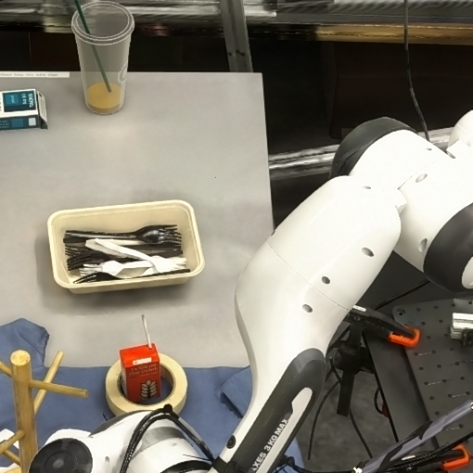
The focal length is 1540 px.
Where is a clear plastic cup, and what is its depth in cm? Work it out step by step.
Pixel: (101, 60)
Endpoints: (81, 74), (126, 74)
Span in the image = 126 − 81 = 45 px
Physical span ≈ 7.2 cm
Depth = focal length × physical span / span in the image = 1540 × 7.2 / 45 = 246.4 cm
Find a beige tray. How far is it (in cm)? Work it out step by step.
Pixel: (184, 221)
Endpoints: (51, 254), (200, 239)
Span in the image = √((200 − 51)² + (254 − 239)²) = 150 px
Physical span ≈ 22.1 cm
Depth = focal length × physical span / span in the image = 1540 × 22.1 / 150 = 226.9 cm
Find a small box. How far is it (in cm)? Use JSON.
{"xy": [21, 106], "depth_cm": 249.3}
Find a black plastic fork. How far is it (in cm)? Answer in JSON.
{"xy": [94, 255], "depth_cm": 228.4}
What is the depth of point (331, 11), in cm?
270.7
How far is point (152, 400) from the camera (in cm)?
214.1
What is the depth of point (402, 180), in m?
1.550
